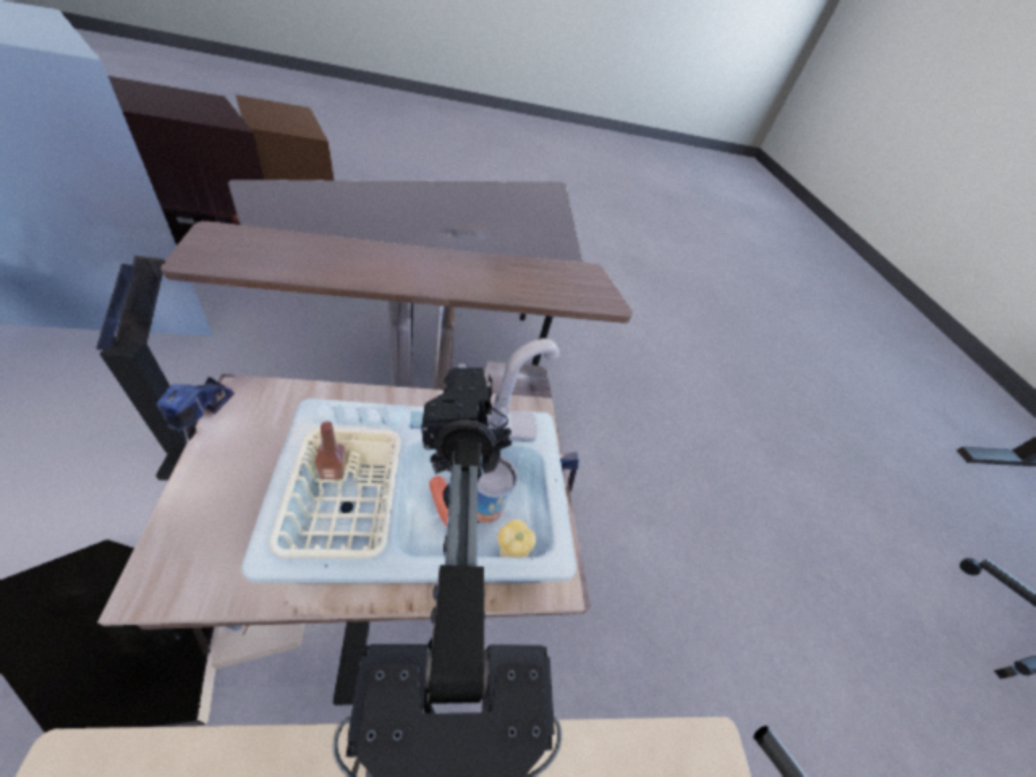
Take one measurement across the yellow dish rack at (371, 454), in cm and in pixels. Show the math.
Actual span ≈ 13.2 cm
Opposite edges: (286, 487), (391, 502)
Apparent span = √((391 − 286)² + (502 − 487)²) = 106 px
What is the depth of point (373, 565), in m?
0.531
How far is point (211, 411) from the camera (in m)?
0.717
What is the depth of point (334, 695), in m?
1.018
